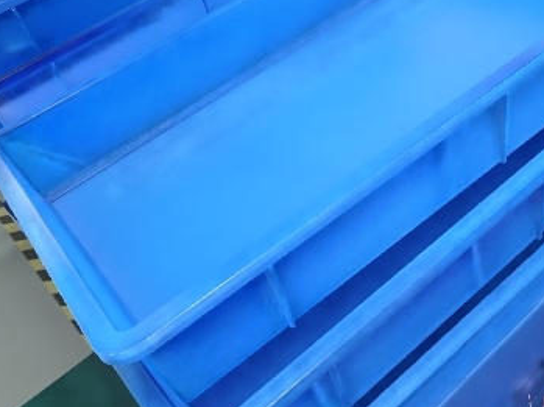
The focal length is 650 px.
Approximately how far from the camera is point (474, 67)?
55.5 centimetres

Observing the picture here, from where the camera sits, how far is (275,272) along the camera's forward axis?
37.1 cm

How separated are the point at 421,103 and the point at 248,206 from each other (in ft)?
0.560

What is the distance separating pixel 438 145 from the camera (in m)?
0.402

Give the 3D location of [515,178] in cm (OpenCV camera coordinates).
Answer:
(15.7, -1.6, 40.8)

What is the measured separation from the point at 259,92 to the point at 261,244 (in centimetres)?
34.6

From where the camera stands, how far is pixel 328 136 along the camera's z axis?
55.2cm

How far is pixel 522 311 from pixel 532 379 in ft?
0.185

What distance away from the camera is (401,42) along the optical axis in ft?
2.112

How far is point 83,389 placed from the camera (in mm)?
614

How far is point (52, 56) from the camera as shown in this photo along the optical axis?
0.707m

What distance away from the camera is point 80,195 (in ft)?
2.057

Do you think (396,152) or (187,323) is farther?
(396,152)

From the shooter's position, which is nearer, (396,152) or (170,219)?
(396,152)

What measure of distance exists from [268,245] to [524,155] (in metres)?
0.294

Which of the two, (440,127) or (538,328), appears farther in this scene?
(538,328)

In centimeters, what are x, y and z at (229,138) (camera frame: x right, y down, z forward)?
(-3.8, -6.1, 61.3)
